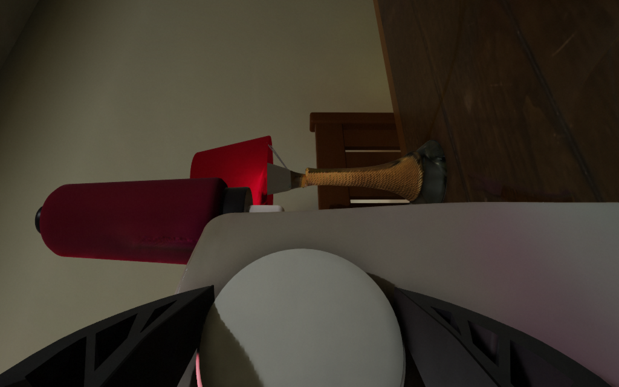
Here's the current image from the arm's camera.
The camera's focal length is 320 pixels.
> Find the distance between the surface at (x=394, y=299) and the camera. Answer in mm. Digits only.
116
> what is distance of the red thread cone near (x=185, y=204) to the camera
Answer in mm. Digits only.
169
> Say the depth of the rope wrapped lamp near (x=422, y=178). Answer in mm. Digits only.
607
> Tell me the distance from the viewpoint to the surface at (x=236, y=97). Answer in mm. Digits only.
1653
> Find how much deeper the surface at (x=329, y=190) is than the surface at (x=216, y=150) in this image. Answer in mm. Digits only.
222
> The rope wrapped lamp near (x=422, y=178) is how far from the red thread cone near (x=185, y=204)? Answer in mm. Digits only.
520
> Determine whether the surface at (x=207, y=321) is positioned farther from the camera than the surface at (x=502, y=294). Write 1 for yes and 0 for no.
0
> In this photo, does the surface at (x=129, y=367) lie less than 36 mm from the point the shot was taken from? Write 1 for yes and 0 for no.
0
